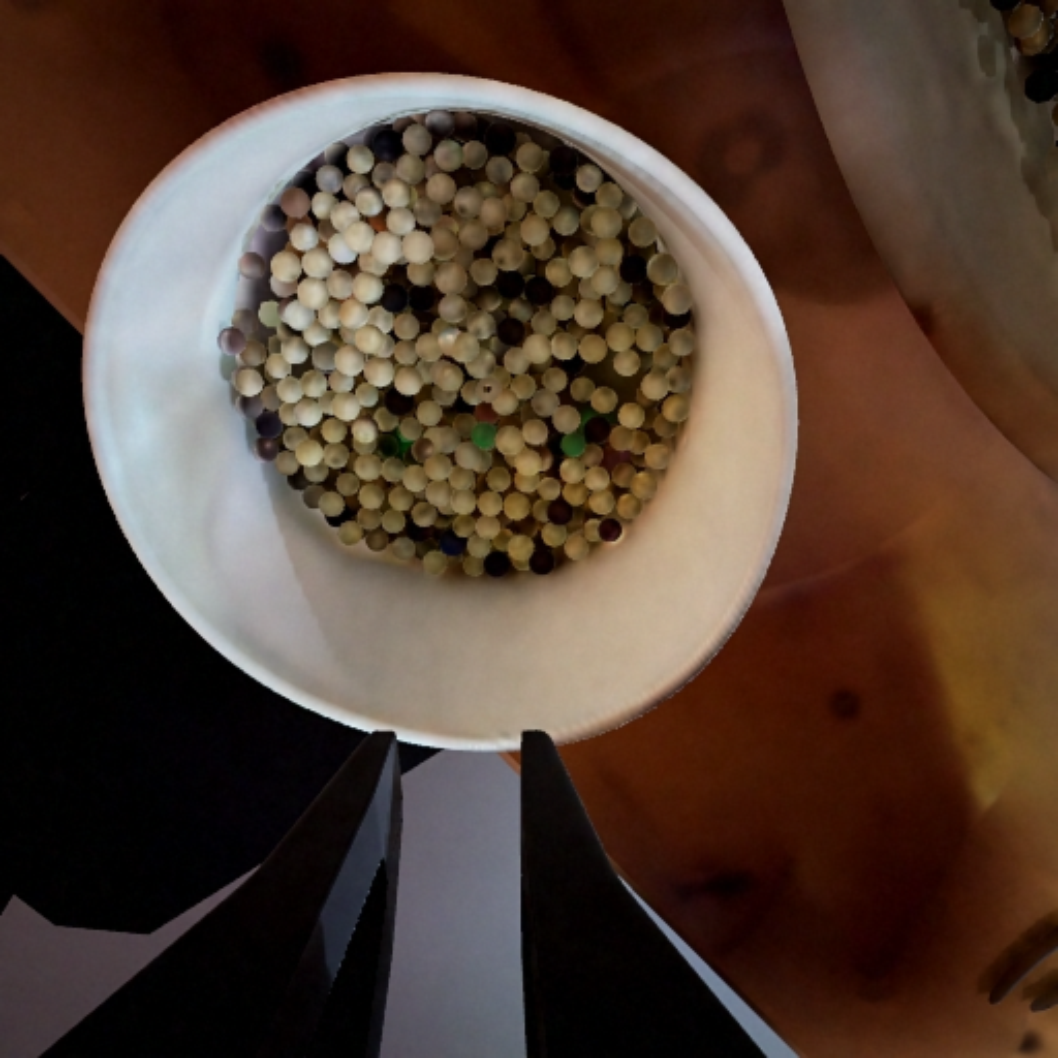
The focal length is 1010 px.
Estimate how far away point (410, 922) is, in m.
1.300
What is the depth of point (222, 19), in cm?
20.8
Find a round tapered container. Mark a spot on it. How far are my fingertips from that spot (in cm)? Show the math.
Where the fingertips would meet: pixel (460, 767), depth: about 12.5 cm
Round tapered container: pixel (647, 348), depth: about 21.2 cm
Ahead = object depth - fingertip depth = 21.2 - 12.5 = 8.7 cm
Right of the fingertips: about 3.3 cm
Down from the fingertips: about -6.7 cm
Total distance = sqrt(ahead^2 + right^2 + down^2) = sqrt(8.7^2 + 3.3^2 + (-6.7)^2) = 11.5 cm
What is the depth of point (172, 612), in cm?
79.4
